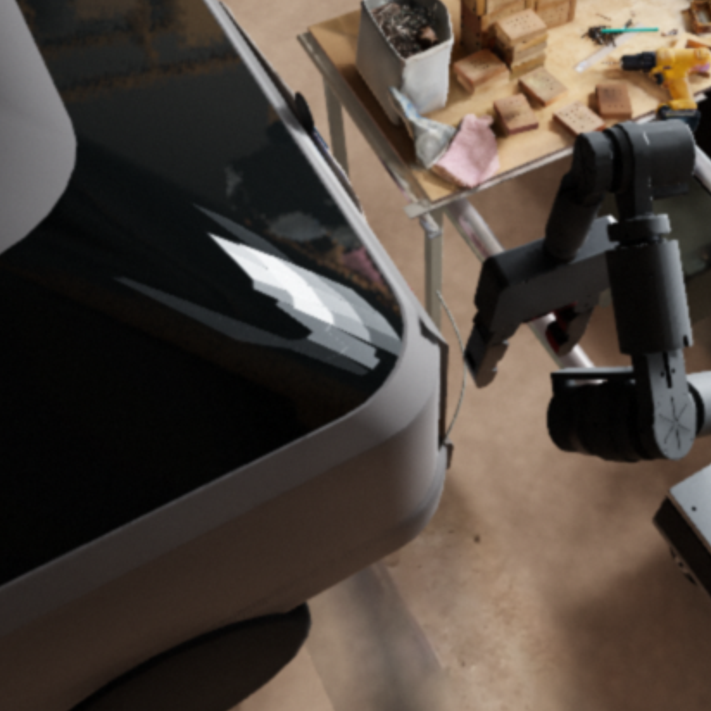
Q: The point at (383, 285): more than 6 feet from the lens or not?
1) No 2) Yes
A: 1
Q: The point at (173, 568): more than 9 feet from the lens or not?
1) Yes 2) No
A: 2
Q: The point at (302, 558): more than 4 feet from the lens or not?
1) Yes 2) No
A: 1
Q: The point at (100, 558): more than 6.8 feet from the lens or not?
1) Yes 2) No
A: 2
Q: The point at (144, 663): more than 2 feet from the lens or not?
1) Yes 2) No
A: 1
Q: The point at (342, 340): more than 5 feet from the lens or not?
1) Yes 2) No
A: 2
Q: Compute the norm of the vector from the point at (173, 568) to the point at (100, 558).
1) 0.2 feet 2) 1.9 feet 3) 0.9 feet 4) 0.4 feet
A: 4
